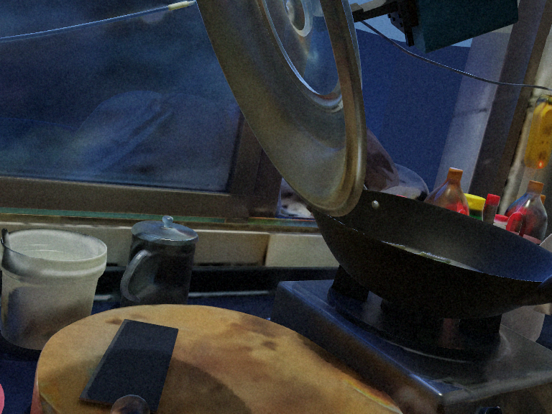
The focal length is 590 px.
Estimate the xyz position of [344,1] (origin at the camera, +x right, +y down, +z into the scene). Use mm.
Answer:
(43, -129, 372)

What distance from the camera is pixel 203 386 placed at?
614 millimetres

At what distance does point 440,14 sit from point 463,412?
0.418 m

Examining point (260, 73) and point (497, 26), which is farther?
point (260, 73)

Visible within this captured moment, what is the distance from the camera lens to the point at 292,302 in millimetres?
856

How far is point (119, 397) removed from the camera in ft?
1.821

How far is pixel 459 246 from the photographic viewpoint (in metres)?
0.967

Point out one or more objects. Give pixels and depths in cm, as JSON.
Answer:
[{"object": "silver steel wok lid", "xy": [317, 110], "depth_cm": 54.1}, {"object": "black wok", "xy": [460, 236], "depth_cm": 97.6}, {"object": "cleaver", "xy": [143, 355], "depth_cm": 64.3}]

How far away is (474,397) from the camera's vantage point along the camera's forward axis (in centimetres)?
66.6

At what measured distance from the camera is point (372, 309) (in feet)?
2.791

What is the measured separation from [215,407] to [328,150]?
27.4 cm

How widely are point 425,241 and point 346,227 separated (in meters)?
0.310

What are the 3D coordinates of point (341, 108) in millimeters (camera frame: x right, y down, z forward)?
(54, -81, 487)

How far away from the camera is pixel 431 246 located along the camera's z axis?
0.977 metres

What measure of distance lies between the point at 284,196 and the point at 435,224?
16.74 inches

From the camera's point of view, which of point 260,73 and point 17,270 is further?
point 17,270

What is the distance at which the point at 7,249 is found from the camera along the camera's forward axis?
0.727m

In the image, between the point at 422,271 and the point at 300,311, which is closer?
the point at 422,271
